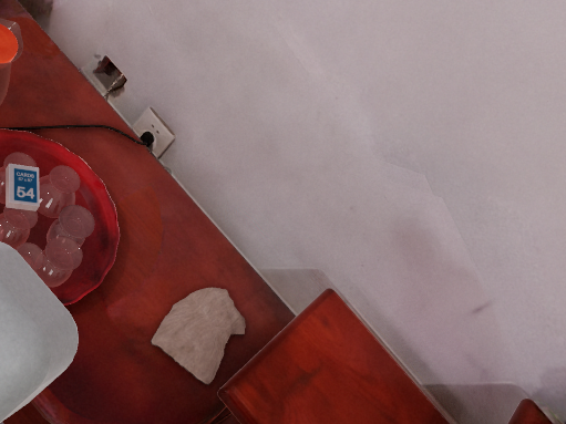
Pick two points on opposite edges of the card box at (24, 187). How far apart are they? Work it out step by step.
True size ≈ 5.6 cm
Edge pixels: (5, 187), (38, 187)
Size in pixels = 38 − 5 = 33 px
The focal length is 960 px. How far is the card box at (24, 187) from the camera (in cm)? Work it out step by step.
Depth = focal length × true size ÷ size in pixels = 960 × 5.6 ÷ 33 = 162.9 cm
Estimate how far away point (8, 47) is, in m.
1.707
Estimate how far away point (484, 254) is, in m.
1.680
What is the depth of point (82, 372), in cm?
164.9
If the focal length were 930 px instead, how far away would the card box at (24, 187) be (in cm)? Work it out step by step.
Depth = focal length × true size ÷ size in pixels = 930 × 5.6 ÷ 33 = 157.8 cm
